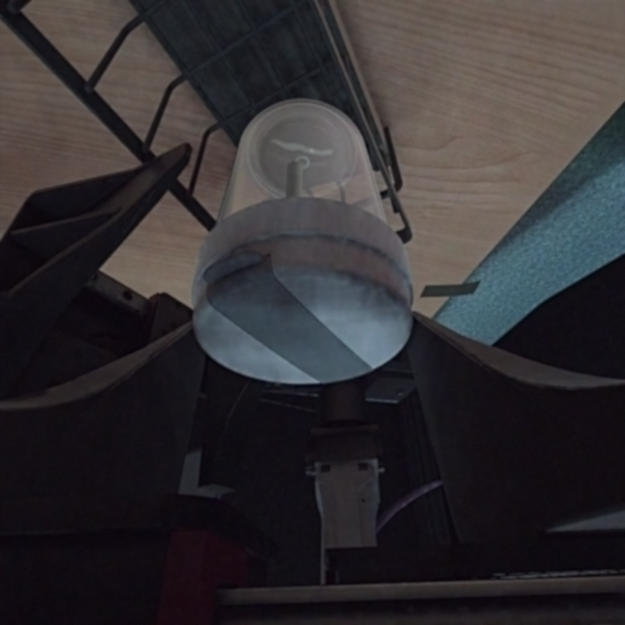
Question: Estimate the camera's range to the spot at (544,356). (in cm) No need to be exact.
Answer: ~114 centimetres

Question: How far does the spot at (143,13) lie from the point of view of this shot? (in cm) No need to be exact.
Answer: ~16 centimetres

Question: How far back from the lens is the spot at (51,288)? (in cm) No need to be exact.
Answer: ~13 centimetres

Question: Camera distance of the spot at (533,334)? (in cm) No need to be exact.
Answer: ~118 centimetres

Question: Camera-wise, the spot at (48,372) or the spot at (196,437), which is closer?
Answer: the spot at (48,372)

Question: how far is the spot at (544,356) from the spot at (196,437) in real life
(in cm) No need to be exact.
Answer: ~124 centimetres

